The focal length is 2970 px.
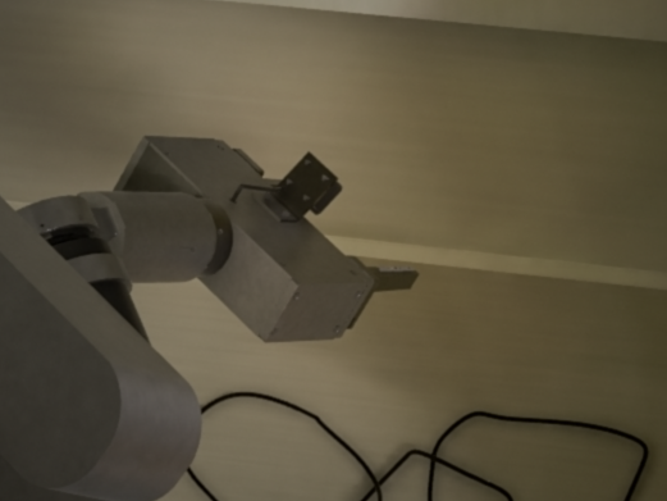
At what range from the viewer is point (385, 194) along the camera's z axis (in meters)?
2.123

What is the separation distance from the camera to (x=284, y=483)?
7.451 feet

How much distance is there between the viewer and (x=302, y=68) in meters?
2.204

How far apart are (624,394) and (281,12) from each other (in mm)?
398

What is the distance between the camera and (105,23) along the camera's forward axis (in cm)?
224.8

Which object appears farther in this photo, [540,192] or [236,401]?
[236,401]

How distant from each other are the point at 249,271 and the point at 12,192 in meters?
0.473

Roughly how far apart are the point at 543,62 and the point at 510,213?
5.73 inches

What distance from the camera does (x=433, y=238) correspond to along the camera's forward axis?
6.871 ft

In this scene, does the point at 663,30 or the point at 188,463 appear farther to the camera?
the point at 663,30

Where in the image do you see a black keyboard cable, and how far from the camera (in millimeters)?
[357,458], 2274 millimeters

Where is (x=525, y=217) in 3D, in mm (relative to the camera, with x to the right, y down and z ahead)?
(136, -24, 2101)

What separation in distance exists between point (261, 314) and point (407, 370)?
24.74 inches

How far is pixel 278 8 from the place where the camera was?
2.245 metres

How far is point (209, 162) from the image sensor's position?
5.842ft

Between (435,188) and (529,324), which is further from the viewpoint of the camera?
(529,324)

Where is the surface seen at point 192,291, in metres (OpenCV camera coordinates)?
(-0.113, 0.033, 2.393)

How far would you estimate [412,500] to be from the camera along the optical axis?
7.391ft
